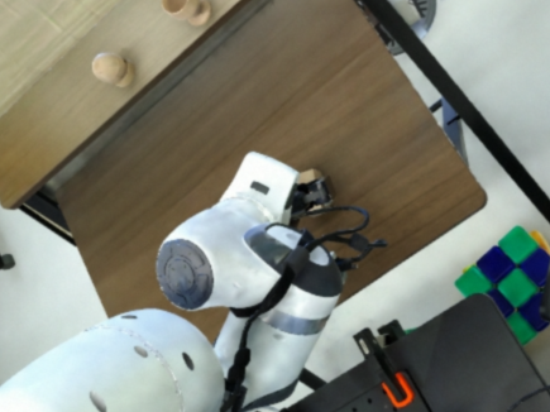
- How far away does pixel 225,120 sit from the point where this was shot? Spell it out.
- One thousand one hundred thirty-five millimetres.
- How far away does pixel 111,173 sit from the point where this was shot? Spell it out.
- One thousand two hundred forty millimetres.
- How far away does pixel 34,250 sit from the point where this was shot? Spell it out.
- Two thousand two hundred ninety millimetres.
- How far away does pixel 519,101 sit from the point where this was shot? Spell it out.
- One thousand six hundred millimetres.
- How far away does pixel 411,357 sit from the point where this was shot? Spell it out.
- Nine hundred twenty-five millimetres.
- How far away does pixel 185,215 sit from the point where this was shot? Spell it out.
- One thousand one hundred fifty-five millimetres.
- Give an estimate of the distance between pixel 34,250 and pixel 144,14. Spell it out.
- One thousand four hundred twelve millimetres.
